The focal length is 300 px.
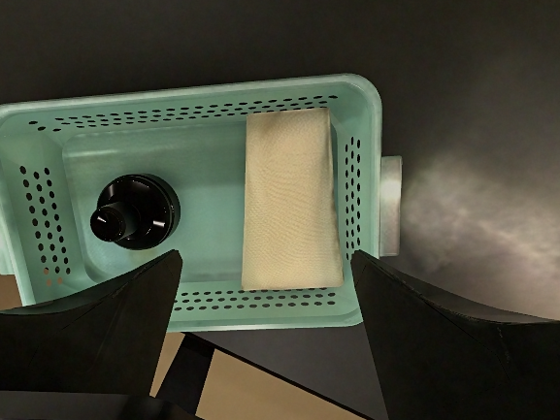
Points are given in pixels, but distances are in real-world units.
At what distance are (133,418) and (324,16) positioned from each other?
283 mm

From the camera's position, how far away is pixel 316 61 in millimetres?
255

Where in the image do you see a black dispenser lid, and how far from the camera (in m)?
[120, 221], 0.201 m

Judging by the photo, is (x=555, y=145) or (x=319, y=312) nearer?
(x=319, y=312)

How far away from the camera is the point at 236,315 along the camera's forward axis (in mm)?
235

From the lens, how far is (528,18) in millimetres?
256

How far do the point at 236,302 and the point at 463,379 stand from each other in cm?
20.1

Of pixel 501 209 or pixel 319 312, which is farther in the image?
pixel 501 209

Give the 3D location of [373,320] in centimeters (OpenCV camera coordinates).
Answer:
(3.6, 4.6, 12.5)

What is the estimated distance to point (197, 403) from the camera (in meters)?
0.357

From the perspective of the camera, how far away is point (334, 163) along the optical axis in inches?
10.45

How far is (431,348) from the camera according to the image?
0.084 m

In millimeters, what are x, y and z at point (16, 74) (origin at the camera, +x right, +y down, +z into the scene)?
(-228, -115, 247)

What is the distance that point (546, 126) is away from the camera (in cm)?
27.0

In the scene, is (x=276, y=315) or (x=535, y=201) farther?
(x=535, y=201)

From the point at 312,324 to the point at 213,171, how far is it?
15.0cm

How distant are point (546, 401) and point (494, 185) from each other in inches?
10.56

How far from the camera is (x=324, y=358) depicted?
0.301 meters
